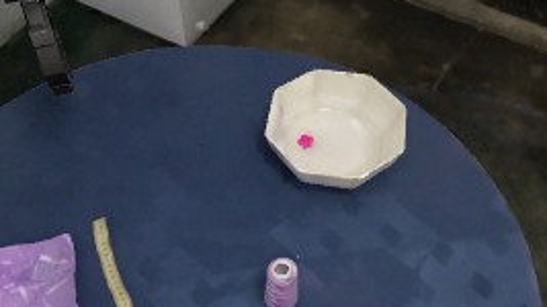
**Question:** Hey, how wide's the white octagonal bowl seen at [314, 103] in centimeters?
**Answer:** Around 22.8 centimeters.

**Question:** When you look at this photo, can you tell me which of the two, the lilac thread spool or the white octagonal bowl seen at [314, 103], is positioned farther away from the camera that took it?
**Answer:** The white octagonal bowl.

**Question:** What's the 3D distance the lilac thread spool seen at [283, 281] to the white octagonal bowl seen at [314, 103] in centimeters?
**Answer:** Around 39.4 centimeters.

